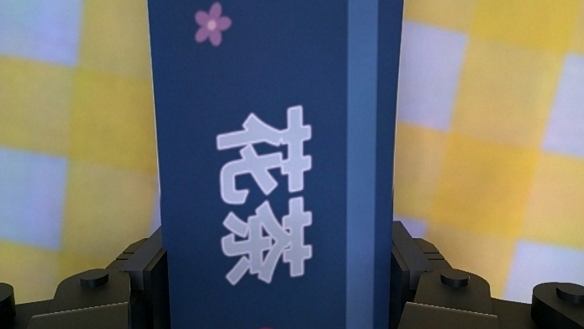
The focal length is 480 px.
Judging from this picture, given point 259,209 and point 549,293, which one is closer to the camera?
point 549,293

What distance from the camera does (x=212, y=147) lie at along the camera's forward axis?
3.98 inches

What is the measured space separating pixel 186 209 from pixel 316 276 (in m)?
0.032

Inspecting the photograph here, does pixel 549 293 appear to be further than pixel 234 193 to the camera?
No

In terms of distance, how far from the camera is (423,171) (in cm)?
14.0

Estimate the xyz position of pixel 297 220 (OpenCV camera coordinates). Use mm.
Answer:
(1, 12, 103)

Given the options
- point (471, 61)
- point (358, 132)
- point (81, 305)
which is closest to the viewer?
point (81, 305)

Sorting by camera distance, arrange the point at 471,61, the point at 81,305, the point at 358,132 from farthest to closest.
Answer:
1. the point at 471,61
2. the point at 358,132
3. the point at 81,305

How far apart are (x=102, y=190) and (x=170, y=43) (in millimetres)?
64

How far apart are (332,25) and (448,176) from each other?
2.60 inches

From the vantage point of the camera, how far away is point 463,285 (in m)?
0.083

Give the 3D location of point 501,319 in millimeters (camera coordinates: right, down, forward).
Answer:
(36, 27, 82)

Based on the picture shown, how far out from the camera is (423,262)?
9.7cm

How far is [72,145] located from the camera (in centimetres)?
14.1

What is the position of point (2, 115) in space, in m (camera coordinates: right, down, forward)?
(-0.084, -0.014, 0.140)

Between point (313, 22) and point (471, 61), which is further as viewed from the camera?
point (471, 61)

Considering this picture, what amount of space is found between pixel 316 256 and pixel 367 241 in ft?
0.038

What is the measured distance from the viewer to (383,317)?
4.20 inches

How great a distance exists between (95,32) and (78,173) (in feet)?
0.135

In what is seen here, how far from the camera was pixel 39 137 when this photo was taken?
140 mm

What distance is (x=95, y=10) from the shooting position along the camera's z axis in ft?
0.439

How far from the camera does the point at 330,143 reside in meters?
0.100
